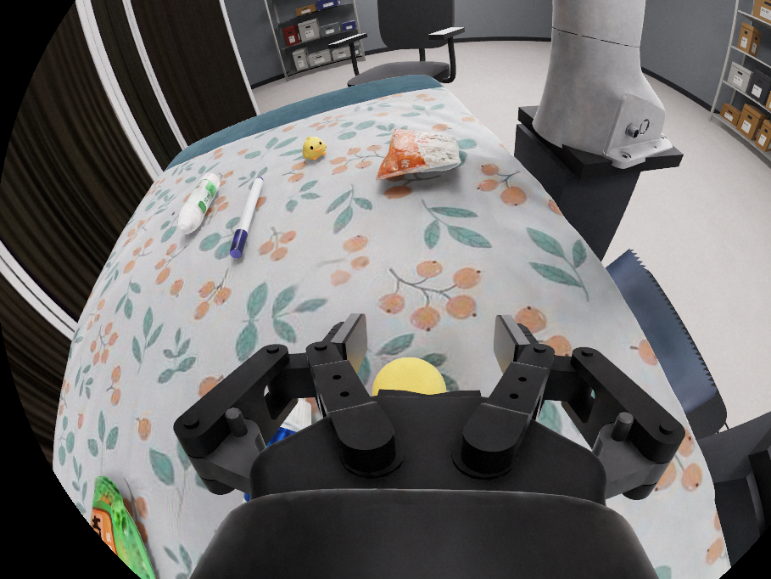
In the wrist camera view, aligning the jaws with the point at (206,263) takes a move of 10.0 inches left and 0.3 inches up.
Only counting the approach direction, the point at (206,263) is forward of the fingertip plane by 4.9 inches.
My fingers reach the point at (450,204) once I move 0.8 inches right, 2.5 inches up and 6.3 inches forward.
The TCP must translate sideways to align with the point at (452,347), by 0.6 inches right.
Aiming the end effector at the point at (452,347) requires, in the camera image, a move down.
